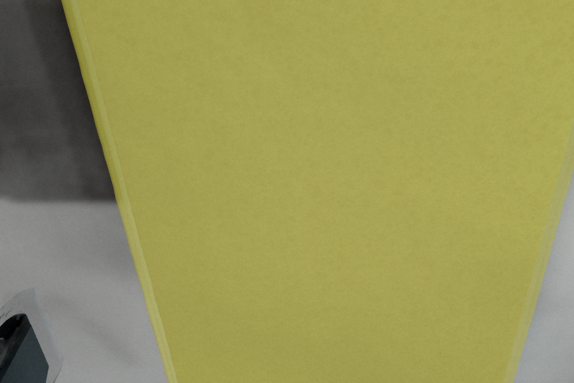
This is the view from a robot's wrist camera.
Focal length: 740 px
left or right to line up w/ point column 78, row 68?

Left, as far as I can tell.

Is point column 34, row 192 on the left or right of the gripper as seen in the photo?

Left, judging by the image.

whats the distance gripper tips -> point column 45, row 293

That's about 97 mm.

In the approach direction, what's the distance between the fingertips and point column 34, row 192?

Something like 48 mm.

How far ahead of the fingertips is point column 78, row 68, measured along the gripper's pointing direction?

It's 47 mm.

